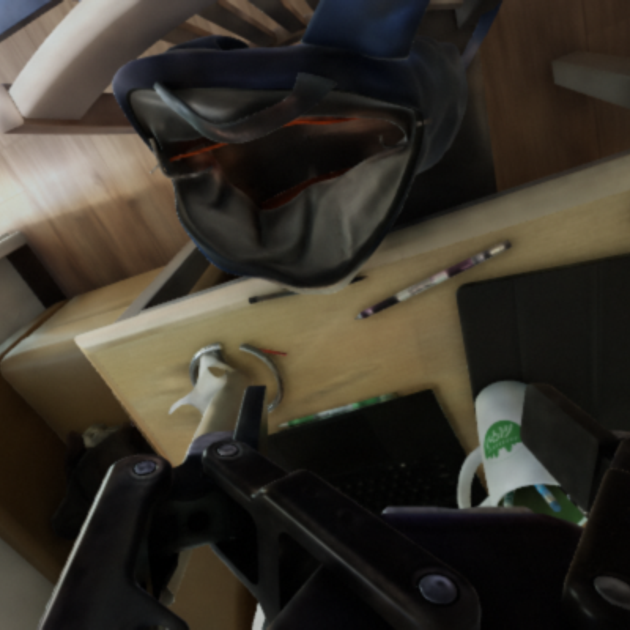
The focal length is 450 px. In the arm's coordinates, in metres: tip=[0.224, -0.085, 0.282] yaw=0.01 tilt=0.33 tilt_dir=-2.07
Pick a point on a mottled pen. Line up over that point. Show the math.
Mottled pen: at (500, 246)
Spot straight below the gripper: (386, 171)
Gap right in the picture ≈ 0.122 m
Gap up in the picture ≈ -0.079 m
Picture right, in the arm's axes = (cos(yaw), sin(yaw)) = (cos(0.01), sin(0.01)) = (1.000, 0.010)
Picture up, in the arm's axes = (-sin(yaw), cos(yaw)) = (-0.010, 1.000)
Move = gap right · picture right + gap up · picture up = 0.122 · (1.000, 0.010) + (-0.079) · (-0.010, 1.000) = (0.123, -0.078) m
New position = tip + move = (0.224, -0.085) + (0.123, -0.078) = (0.347, -0.163) m
Distance to move = √(0.123² + (-0.078)²) = 0.146 m
Lined up before moving (within 0.02 m)? 0.146 ≥ 0.02, so no
